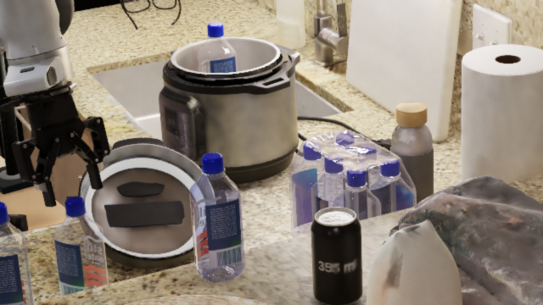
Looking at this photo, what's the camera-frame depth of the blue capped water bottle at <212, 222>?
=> 1.95 metres
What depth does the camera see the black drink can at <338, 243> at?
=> 1.87 metres
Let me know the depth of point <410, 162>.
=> 2.27 metres
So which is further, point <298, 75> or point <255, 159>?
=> point <298, 75>
